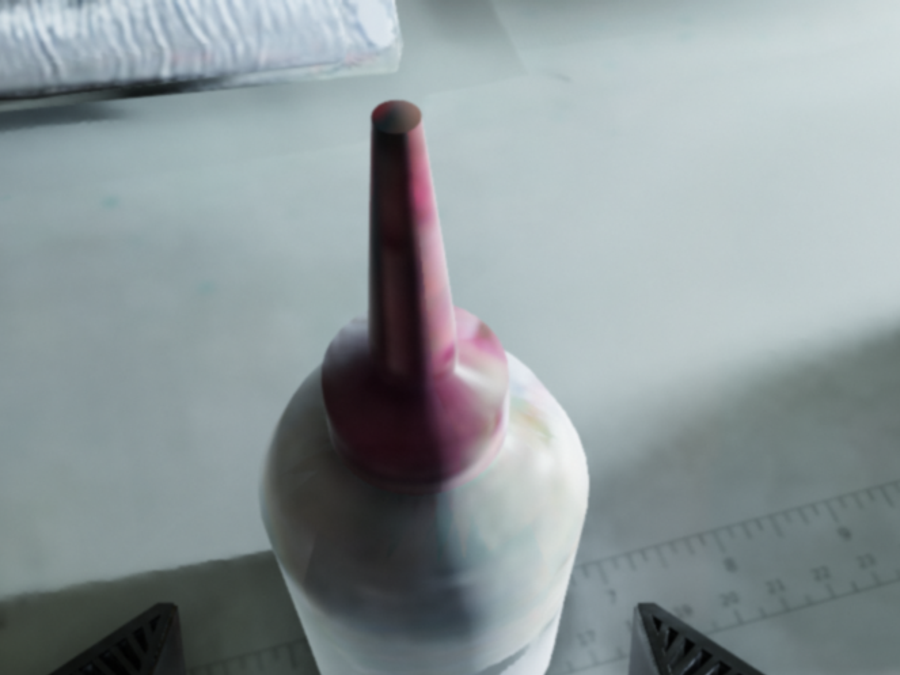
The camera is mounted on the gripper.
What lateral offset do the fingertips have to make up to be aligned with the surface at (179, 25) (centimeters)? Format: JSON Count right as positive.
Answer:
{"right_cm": -5.6}
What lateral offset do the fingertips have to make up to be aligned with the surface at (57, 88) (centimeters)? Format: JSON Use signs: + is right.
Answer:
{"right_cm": -8.5}
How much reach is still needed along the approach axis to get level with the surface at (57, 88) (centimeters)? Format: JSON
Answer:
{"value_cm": 11.6}
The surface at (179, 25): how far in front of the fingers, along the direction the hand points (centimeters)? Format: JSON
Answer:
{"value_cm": 12.3}
